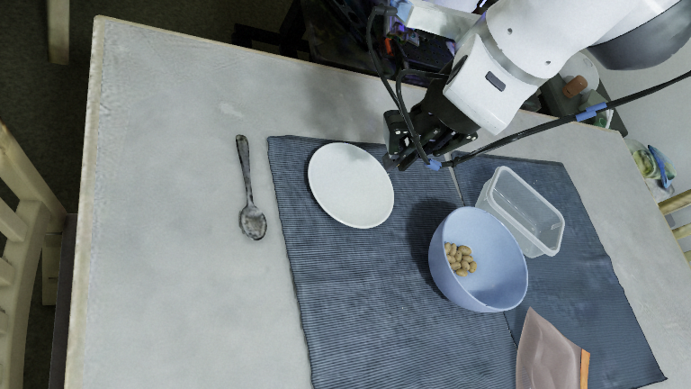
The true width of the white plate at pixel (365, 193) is 13.8 centimetres.
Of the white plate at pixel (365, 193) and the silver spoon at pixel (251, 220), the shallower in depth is the silver spoon.
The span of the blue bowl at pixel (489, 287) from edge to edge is 15.1 centimetres.
